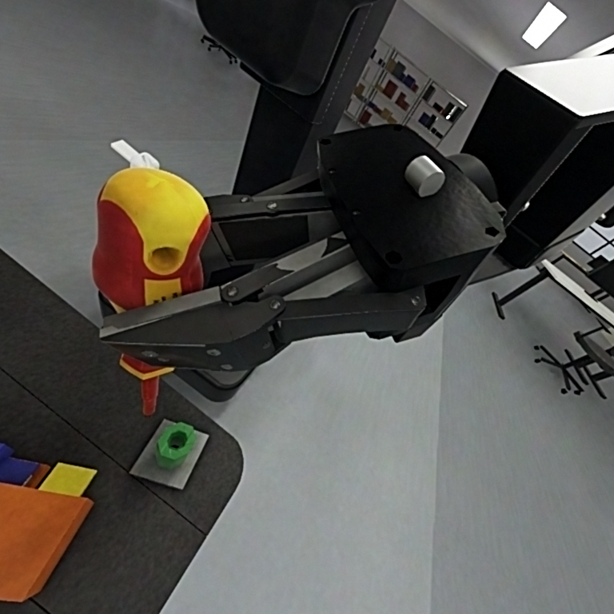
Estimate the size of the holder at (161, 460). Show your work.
True size ~ 5.5 cm
Edge pixels: (147, 443), (194, 466)
Size in pixels = sqrt((194 - 147)**2 + (466 - 443)**2) = 52 px
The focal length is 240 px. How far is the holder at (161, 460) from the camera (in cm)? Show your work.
Depth = focal length * true size / size in pixels = 240 * 5.5 / 52 = 25.4 cm
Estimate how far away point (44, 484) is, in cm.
19.1
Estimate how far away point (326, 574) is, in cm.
80.1
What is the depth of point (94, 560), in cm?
20.7
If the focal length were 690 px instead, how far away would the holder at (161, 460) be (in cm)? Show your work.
Depth = focal length * true size / size in pixels = 690 * 5.5 / 52 = 73.0 cm
